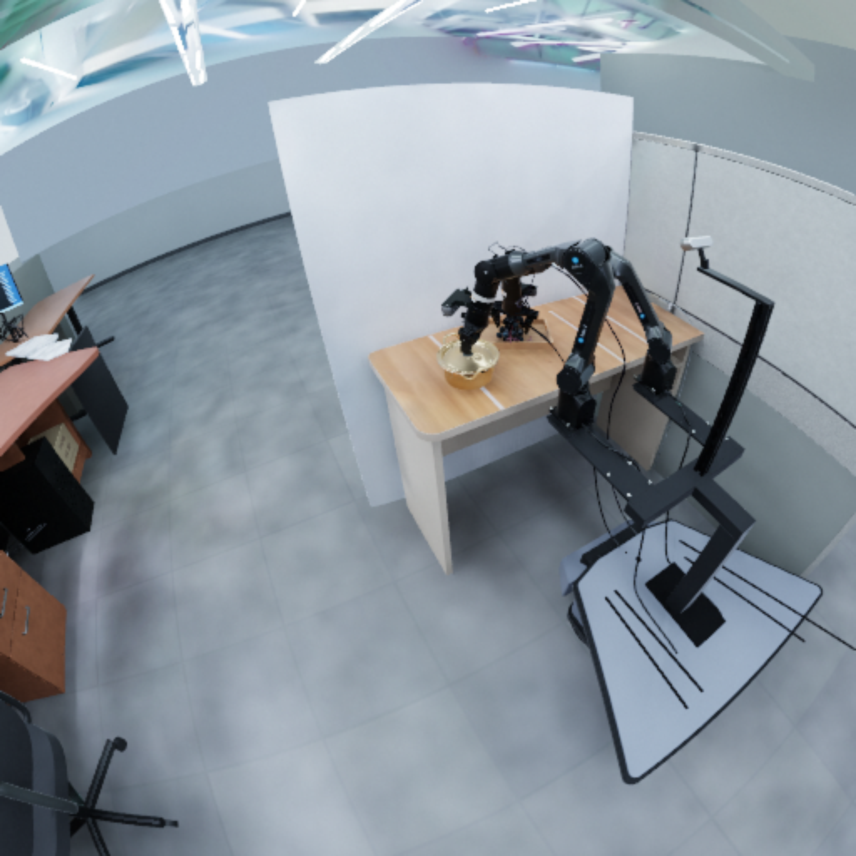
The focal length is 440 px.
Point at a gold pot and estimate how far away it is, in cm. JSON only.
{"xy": [484, 373], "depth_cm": 112.4}
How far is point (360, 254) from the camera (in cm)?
113.9
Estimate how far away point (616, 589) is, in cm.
112.9
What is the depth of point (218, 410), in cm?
247.1
